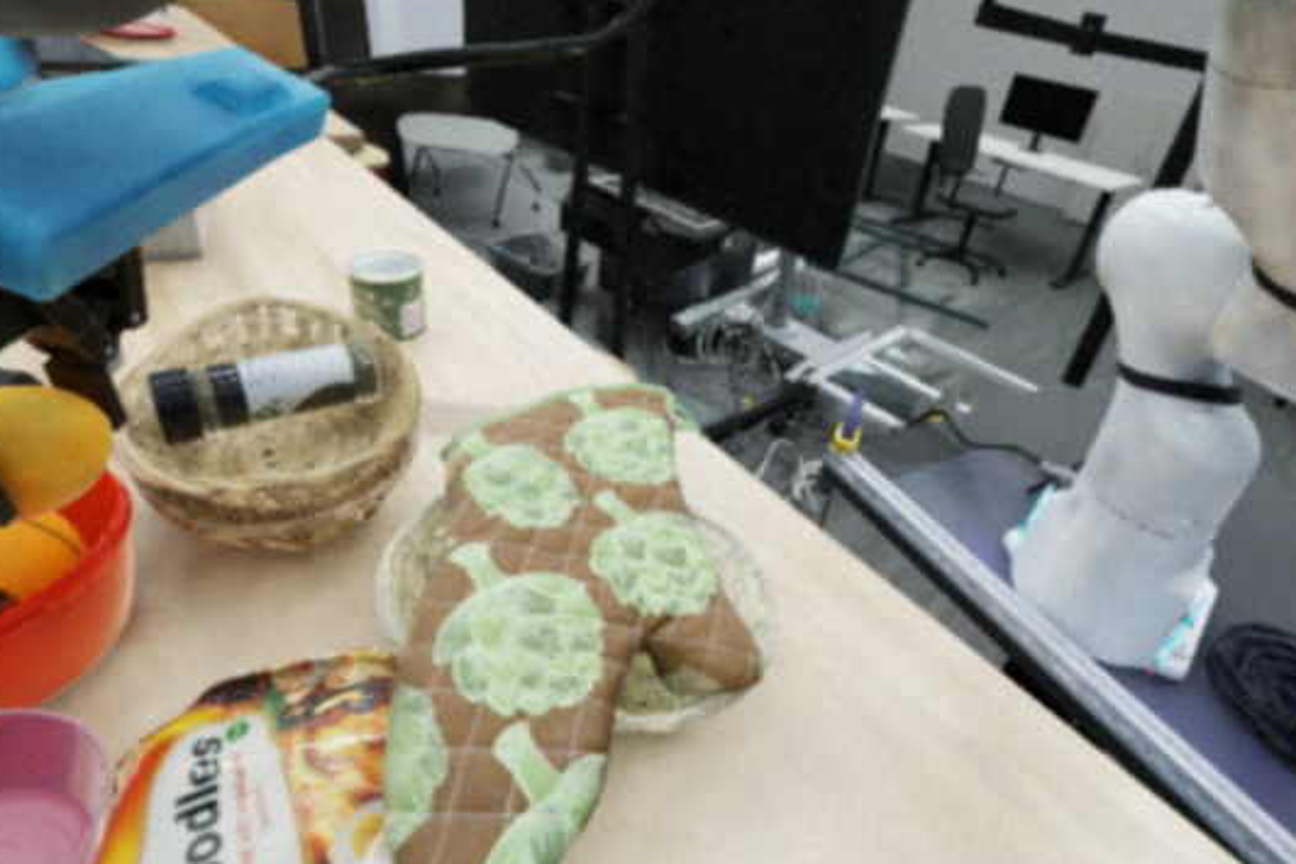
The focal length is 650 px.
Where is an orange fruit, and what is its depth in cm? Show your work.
Location: (40, 452)
Edges: (14, 385), (77, 497)
Size in pixels = √((77 − 14)² + (497 − 385)²) = 129 px
Actual size ≈ 5.4 cm
Depth = focal length × actual size / size in pixels = 650 × 5.4 / 129 = 27.2 cm
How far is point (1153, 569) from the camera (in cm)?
54.7
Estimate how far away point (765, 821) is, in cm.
33.9
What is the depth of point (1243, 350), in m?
0.455
